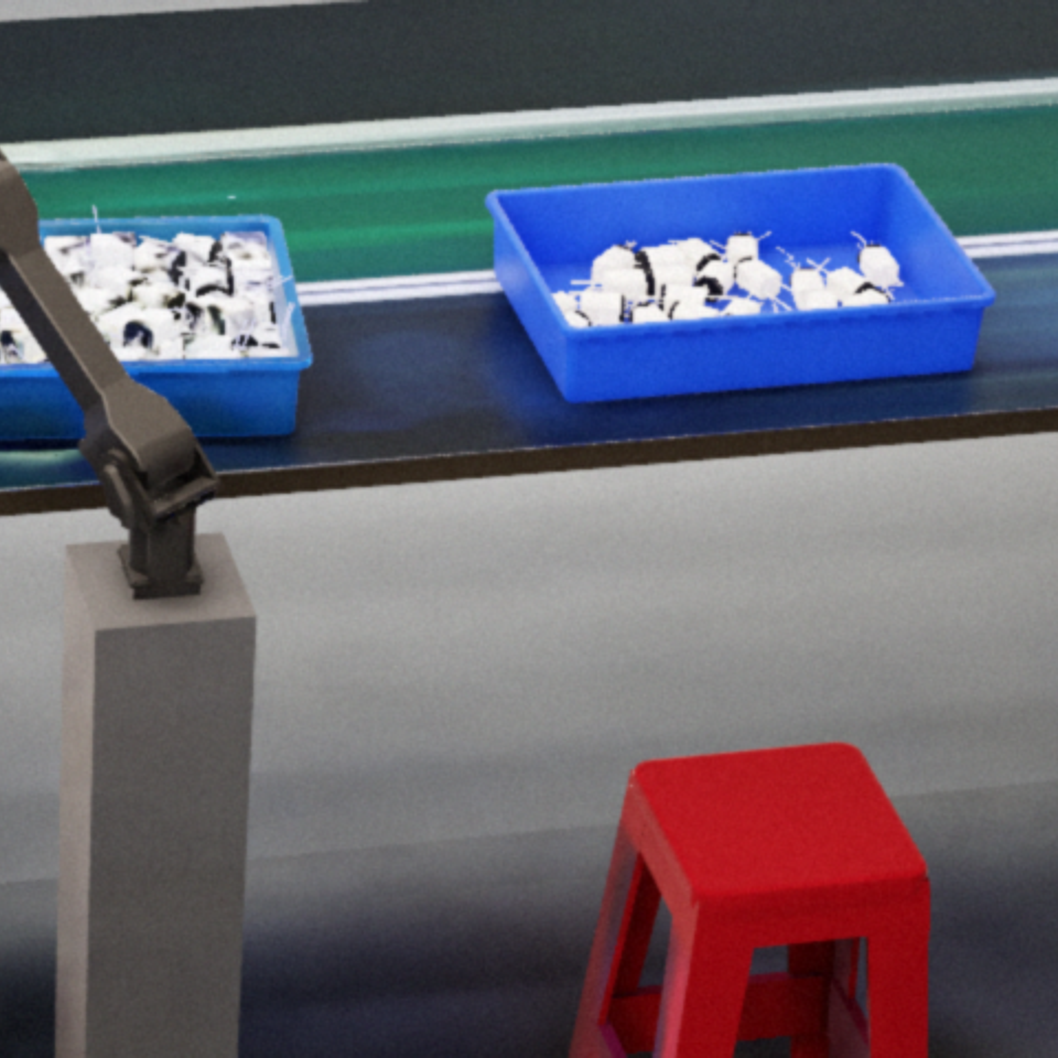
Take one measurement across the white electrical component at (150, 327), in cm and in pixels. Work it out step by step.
Physical size ≈ 5.2 cm
Opposite edges: (125, 344), (172, 313)
Size in the image = sqrt((172 - 125)^2 + (344 - 313)^2) = 56 px
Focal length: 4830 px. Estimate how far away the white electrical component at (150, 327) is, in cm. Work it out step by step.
Depth = focal length * physical size / size in the image = 4830 * 5.2 / 56 = 448.5 cm
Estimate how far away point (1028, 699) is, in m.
5.38
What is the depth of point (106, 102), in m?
4.95
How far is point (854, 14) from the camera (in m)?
5.22
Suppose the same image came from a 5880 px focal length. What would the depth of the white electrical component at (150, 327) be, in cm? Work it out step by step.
Depth = focal length * physical size / size in the image = 5880 * 5.2 / 56 = 546.0 cm
